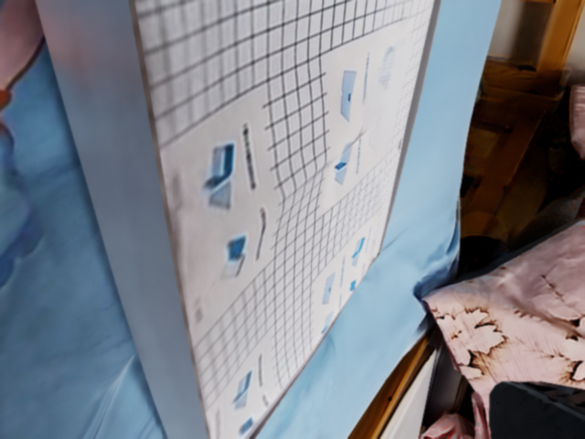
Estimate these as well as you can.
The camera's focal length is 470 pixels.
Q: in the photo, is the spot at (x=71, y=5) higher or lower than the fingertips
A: higher
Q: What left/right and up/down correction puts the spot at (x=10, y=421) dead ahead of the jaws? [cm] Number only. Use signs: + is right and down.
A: -9.8, +5.7
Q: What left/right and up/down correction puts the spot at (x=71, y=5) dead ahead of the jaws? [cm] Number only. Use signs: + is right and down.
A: -5.0, -8.0
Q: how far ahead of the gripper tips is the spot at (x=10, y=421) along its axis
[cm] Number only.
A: 9.0
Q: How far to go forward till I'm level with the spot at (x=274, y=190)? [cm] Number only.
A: 13.9
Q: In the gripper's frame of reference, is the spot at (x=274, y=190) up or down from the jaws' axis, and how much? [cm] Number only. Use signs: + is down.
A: -2.8
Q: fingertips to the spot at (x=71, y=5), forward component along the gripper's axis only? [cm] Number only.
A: 5.1
